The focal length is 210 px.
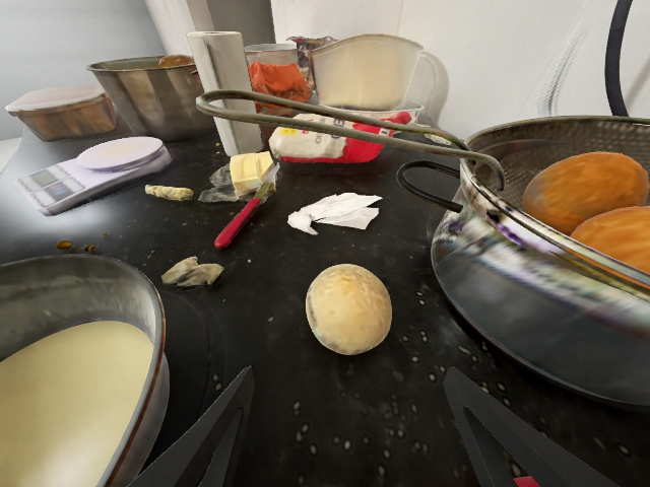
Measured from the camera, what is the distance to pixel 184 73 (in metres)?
0.45

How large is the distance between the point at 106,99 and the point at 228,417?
35.41 inches

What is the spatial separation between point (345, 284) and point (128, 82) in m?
0.61

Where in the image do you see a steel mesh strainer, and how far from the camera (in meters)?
(515,176), 0.247 meters

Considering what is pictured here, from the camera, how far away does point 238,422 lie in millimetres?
91

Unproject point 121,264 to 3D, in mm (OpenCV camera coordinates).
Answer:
(-144, 15, 146)

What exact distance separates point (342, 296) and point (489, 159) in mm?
119

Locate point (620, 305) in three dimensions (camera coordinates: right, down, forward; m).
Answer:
(0.161, 0.034, 0.113)

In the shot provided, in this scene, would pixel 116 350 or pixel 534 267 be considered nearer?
pixel 534 267

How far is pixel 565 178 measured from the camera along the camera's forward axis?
7.20 inches

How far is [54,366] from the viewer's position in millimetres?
152

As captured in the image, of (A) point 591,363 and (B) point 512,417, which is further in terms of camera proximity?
(A) point 591,363

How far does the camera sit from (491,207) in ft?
0.49

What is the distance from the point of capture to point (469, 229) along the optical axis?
181mm

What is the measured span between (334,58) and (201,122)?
35.4cm

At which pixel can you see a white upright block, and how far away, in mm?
(222, 53), 348 mm

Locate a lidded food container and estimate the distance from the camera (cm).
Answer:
[99,121], 55.5 cm

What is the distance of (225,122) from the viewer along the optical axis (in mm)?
413

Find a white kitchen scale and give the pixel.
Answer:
(91, 166)

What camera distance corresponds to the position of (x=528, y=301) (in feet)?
0.49

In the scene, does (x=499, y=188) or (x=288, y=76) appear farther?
(x=288, y=76)

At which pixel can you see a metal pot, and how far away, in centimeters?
(584, 350), 13.7 centimeters
